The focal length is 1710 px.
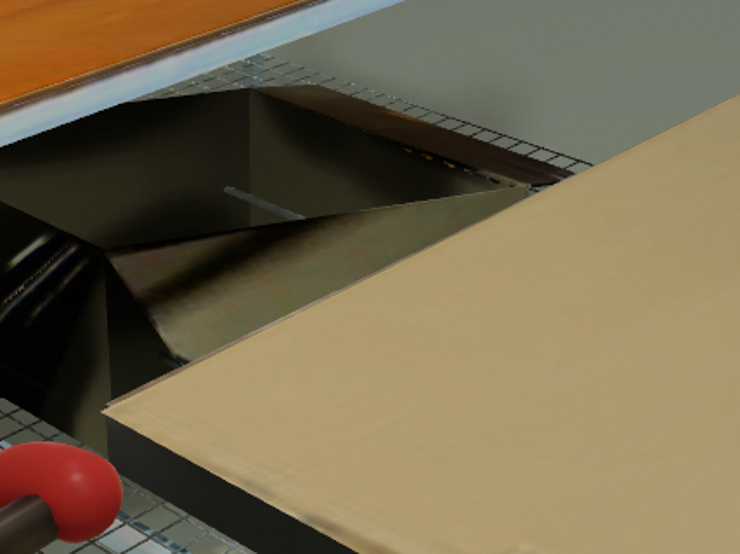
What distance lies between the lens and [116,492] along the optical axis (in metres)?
0.74

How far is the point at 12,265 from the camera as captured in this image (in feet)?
6.32

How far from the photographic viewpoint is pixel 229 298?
178.5 cm

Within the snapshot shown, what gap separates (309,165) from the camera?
2205 mm

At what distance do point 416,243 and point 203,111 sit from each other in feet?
1.54

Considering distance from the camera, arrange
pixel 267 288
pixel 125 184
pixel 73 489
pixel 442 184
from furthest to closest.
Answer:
pixel 125 184
pixel 442 184
pixel 267 288
pixel 73 489

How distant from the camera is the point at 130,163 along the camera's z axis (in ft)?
7.27

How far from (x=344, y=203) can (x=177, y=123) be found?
0.24m

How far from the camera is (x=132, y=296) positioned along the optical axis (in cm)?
183.7

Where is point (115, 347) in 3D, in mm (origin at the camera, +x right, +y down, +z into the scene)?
(-276, 76, 1856)

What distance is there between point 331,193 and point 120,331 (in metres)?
0.44

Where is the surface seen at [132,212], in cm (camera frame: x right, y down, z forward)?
(-31.2, -8.5, 224.7)

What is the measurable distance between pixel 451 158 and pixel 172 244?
39.3 cm

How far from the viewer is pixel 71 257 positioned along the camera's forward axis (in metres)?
1.84

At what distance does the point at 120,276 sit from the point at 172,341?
101mm

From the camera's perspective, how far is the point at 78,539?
74.0 cm

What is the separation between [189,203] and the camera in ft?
7.46

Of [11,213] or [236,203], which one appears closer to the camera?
[11,213]

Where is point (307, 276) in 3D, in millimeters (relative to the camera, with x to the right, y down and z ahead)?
(-66, -1, 1824)

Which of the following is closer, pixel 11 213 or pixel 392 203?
pixel 11 213

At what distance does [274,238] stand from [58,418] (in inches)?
13.71

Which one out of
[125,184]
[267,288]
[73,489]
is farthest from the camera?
[125,184]
